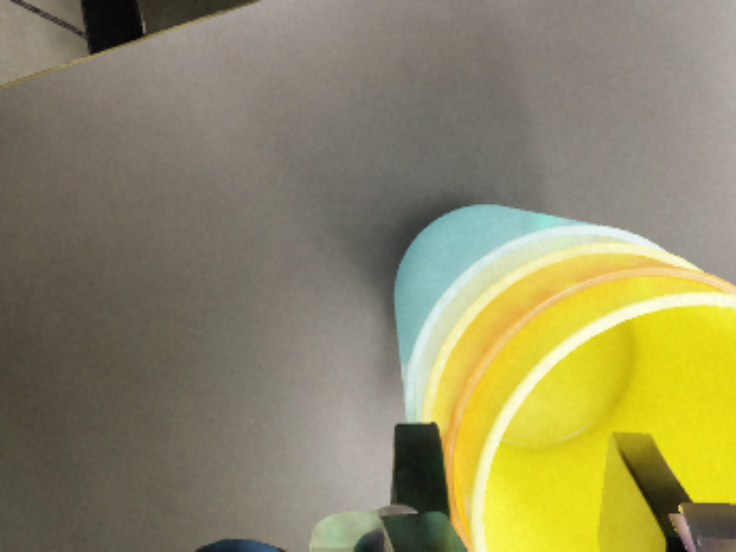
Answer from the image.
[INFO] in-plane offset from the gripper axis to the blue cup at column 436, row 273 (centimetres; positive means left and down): (0.9, -1.3)
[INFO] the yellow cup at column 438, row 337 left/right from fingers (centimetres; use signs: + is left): 1.0
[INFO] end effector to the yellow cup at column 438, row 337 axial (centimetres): 5.7
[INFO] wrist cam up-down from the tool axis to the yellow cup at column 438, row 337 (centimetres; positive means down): -0.7
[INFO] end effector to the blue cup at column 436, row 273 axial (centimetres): 8.9
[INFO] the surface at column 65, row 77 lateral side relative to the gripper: left
